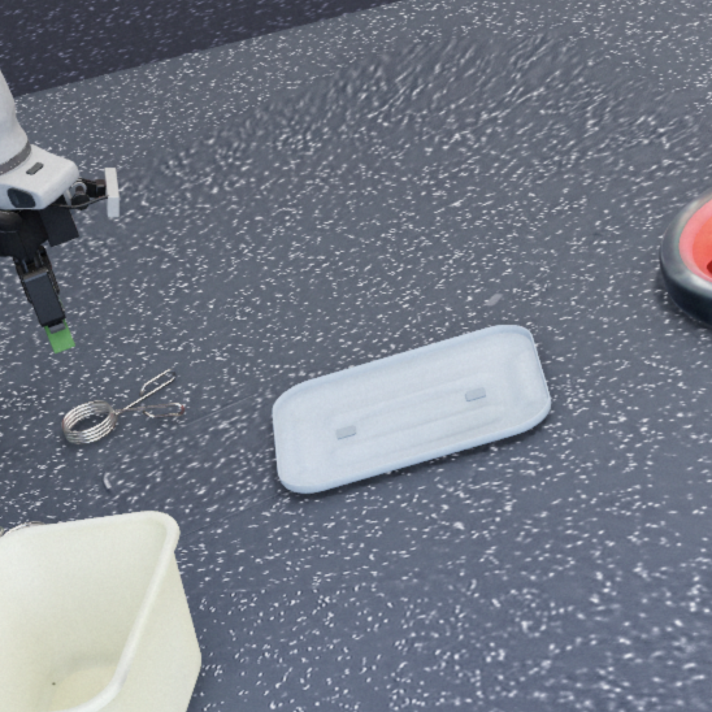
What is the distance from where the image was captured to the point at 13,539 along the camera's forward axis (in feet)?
7.040

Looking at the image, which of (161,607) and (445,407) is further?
(445,407)

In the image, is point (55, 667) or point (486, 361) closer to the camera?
point (55, 667)

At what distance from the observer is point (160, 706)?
2024 mm

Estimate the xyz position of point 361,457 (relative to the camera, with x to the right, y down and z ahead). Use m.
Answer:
(0.006, 0.103, 2.364)

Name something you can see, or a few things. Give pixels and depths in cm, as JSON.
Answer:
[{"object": "white plastic lid", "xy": [325, 445], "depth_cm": 240.5}, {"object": "silver spring clip", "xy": [105, 429], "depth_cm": 255.0}]

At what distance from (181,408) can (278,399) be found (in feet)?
0.387

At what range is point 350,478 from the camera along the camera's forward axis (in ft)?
7.608

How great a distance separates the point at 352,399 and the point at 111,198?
33.0 cm

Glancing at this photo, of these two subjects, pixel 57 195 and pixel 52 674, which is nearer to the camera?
pixel 52 674

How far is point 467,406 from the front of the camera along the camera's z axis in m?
2.390

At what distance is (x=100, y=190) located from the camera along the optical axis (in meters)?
2.428

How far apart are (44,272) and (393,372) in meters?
0.382

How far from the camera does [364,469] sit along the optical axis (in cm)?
233.6

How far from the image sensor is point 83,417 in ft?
8.507

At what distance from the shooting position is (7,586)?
2150 mm

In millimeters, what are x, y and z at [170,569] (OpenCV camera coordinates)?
(-164, 189, 2076)

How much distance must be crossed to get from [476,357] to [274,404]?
218 mm
